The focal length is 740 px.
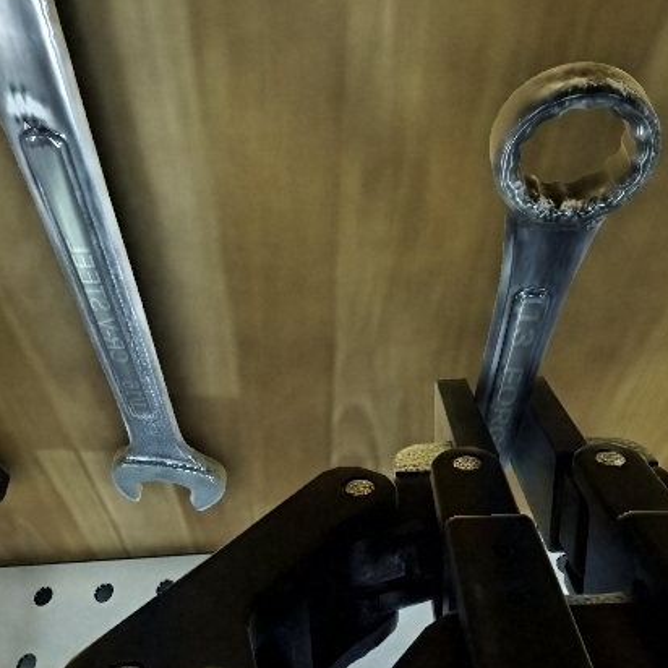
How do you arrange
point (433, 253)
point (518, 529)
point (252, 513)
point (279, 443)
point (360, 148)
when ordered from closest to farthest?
point (518, 529) → point (360, 148) → point (433, 253) → point (279, 443) → point (252, 513)

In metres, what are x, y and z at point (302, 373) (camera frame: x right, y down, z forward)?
(-0.009, 0.011, 0.204)

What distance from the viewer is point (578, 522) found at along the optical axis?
0.407 ft

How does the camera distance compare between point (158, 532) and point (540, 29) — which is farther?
point (158, 532)

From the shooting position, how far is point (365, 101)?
13.7 centimetres

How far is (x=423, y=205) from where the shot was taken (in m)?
0.156

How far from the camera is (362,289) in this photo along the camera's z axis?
0.580 ft

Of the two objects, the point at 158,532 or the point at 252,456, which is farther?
the point at 158,532

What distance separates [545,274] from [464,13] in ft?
0.151

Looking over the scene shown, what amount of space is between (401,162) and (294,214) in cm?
2.6

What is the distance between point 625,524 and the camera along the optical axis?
0.324 feet

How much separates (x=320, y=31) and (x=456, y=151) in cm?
3.6

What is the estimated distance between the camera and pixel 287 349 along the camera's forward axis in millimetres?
196

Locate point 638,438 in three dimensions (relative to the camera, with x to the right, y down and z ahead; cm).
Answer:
(9.5, 3.3, 22.7)

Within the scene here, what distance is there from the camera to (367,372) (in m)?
0.203

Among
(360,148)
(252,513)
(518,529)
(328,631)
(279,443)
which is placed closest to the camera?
(518,529)

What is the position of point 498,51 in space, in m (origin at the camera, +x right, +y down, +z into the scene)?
(0.029, -0.049, 0.129)

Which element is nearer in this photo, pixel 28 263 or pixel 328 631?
pixel 328 631

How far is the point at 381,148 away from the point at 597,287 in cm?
6.6

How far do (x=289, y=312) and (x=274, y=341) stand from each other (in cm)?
1.2

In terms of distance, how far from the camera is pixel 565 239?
0.366 ft

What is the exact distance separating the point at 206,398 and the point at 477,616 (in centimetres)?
14.5

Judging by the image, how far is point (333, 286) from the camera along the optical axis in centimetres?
17.6
